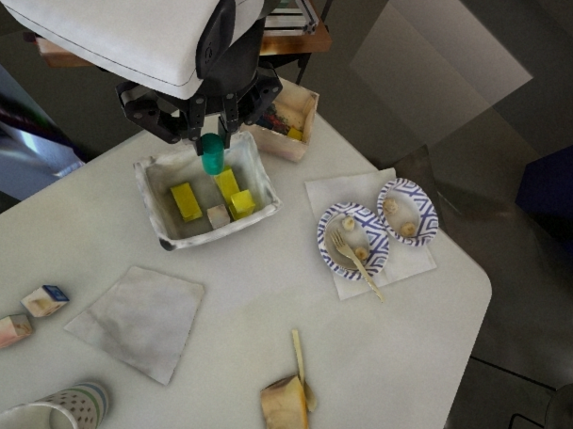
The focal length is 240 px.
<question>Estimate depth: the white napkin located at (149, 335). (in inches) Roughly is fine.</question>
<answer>Around 14 inches.</answer>
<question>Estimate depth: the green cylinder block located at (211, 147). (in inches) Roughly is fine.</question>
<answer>Around 11 inches.</answer>
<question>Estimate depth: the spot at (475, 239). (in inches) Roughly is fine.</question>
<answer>Around 63 inches.</answer>
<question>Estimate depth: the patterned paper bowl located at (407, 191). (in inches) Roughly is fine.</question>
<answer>Around 21 inches.</answer>
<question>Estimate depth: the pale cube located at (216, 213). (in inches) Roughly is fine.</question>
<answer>Around 16 inches.</answer>
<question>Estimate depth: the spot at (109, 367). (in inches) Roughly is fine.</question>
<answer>Around 13 inches.</answer>
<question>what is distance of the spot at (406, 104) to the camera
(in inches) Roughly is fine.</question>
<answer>Around 71 inches.</answer>
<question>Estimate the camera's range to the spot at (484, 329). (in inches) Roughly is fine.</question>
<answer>Around 55 inches.</answer>
